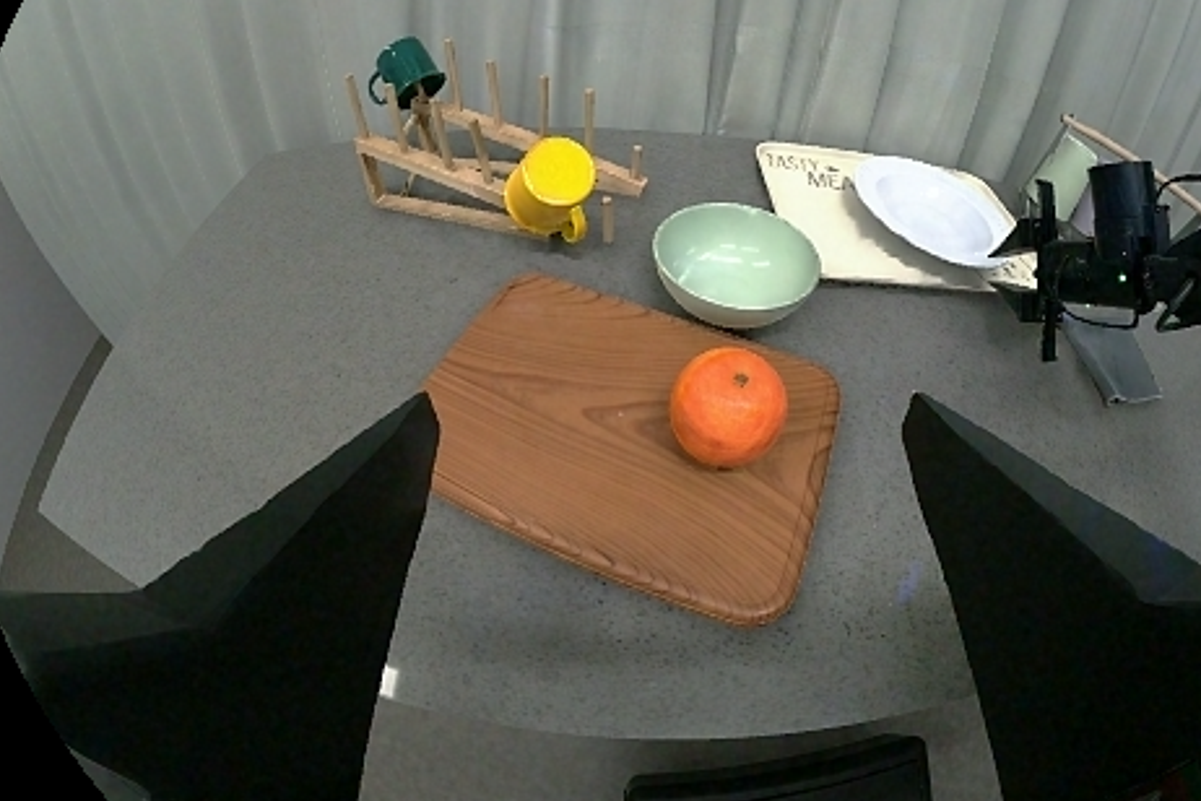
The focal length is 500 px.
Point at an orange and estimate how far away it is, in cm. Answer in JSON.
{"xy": [721, 412], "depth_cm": 27.6}
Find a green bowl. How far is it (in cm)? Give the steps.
Position in the image: (705, 245)
Edge pixels: (657, 265), (821, 265)
Apparent size = 821 - 657 = 164 px
Physical size: about 14.4 cm
Distance = focal length * physical size / apparent size = 500 * 14.4 / 164 = 43.9 cm
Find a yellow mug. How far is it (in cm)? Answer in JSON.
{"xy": [562, 165], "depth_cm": 40.5}
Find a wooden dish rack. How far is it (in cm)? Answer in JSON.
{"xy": [492, 128], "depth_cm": 52.9}
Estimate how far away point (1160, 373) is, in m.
0.42
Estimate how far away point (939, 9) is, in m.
0.50
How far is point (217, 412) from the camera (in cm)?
33.5
